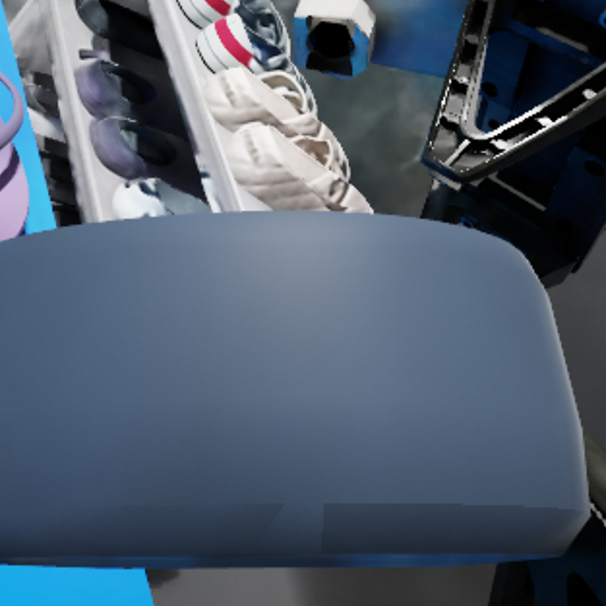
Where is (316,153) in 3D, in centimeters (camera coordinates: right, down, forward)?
(1.6, -18.2, 88.0)

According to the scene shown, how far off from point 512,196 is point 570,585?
23.6 cm

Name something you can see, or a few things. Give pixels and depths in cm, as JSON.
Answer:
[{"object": "dark gray slide sandal", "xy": [173, 452], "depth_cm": 5.7}, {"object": "dark shoe", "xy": [93, 18], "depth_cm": 106.3}]

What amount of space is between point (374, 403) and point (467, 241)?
0.060ft

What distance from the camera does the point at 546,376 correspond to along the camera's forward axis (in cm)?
6.9

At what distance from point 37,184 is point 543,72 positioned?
351 millimetres

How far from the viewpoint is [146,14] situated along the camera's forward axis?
4.039 ft

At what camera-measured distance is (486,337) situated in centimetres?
6.5

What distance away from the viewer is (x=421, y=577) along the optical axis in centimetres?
104.1

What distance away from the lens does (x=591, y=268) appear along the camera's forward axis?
3.016 ft

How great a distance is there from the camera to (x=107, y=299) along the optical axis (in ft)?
0.197

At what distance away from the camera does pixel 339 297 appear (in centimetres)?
6.1

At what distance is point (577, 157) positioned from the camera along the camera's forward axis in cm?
26.7

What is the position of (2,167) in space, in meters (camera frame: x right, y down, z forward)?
(-0.191, -0.085, 0.444)
